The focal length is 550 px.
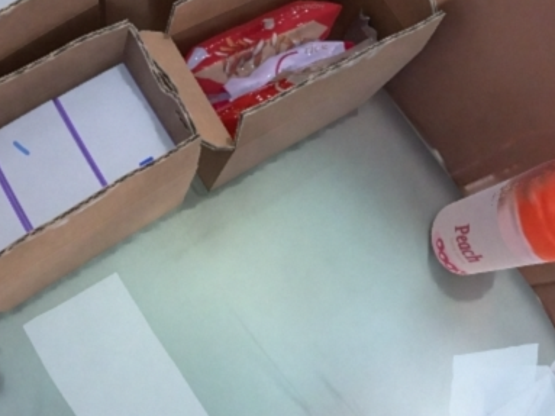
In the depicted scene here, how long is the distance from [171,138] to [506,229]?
11.52 inches

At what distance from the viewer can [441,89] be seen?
21.04 inches

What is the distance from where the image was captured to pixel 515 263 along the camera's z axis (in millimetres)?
482

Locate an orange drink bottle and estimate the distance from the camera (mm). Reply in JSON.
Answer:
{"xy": [551, 205], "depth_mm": 403}

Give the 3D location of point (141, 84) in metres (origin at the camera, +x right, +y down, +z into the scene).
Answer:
(-0.102, -0.090, 0.397)

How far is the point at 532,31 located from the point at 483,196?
0.561ft

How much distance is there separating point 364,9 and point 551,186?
24.0 cm

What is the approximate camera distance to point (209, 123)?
384 millimetres

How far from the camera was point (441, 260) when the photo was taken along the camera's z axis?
1.896 ft

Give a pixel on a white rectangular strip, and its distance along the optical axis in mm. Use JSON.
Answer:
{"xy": [144, 389], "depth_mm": 484}

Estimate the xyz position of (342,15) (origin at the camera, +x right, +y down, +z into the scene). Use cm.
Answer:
(6.5, -19.4, 53.2)

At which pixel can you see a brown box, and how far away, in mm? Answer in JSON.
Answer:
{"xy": [116, 210], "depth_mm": 365}

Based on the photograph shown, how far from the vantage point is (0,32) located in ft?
0.988

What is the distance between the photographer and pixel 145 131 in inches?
15.65

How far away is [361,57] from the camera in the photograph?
0.386m

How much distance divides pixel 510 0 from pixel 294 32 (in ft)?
0.620

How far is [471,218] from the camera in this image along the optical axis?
0.510 metres
